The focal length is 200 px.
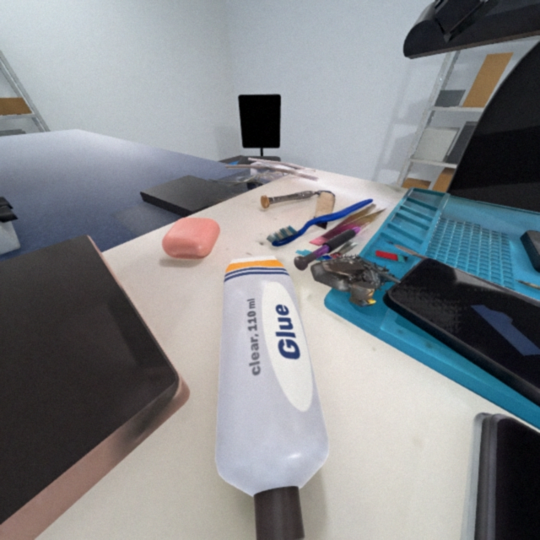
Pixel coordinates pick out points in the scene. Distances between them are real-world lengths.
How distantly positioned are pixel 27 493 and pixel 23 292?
0.131m

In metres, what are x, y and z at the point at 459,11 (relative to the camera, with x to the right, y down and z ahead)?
(0.500, -0.683, 0.529)

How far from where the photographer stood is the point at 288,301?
5.41 inches

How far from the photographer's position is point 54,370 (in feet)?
0.332

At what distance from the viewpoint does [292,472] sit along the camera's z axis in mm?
69

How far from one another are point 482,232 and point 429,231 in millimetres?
66

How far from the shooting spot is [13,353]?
0.355ft

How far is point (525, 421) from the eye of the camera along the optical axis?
0.339 ft

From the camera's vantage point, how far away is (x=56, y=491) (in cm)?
7.4

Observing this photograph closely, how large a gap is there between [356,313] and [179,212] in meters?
0.329

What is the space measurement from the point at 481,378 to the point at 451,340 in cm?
2.1

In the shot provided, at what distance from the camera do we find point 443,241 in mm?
220

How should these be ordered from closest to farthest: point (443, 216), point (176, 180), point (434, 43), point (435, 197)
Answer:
point (443, 216) < point (435, 197) < point (176, 180) < point (434, 43)

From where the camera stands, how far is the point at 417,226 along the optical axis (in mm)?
245

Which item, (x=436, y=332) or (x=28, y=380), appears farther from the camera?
(x=436, y=332)

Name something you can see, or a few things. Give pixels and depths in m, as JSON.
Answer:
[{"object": "pink eraser", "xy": [185, 241], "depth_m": 0.192}, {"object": "black phone", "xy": [484, 327], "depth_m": 0.122}]

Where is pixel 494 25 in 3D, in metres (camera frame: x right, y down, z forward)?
(0.580, -0.633, 0.520)
